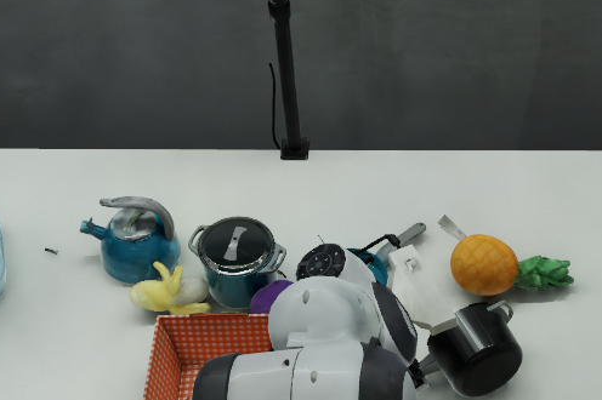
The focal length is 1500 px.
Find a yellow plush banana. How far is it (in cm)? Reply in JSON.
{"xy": [147, 292], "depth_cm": 220.0}
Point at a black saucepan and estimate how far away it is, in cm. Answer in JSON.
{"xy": [472, 350], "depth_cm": 201.8}
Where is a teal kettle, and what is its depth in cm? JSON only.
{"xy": [131, 270], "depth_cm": 226.0}
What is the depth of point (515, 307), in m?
2.19
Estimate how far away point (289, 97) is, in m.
2.37
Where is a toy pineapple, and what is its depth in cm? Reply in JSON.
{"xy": [497, 264], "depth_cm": 215.9}
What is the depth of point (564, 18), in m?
2.88
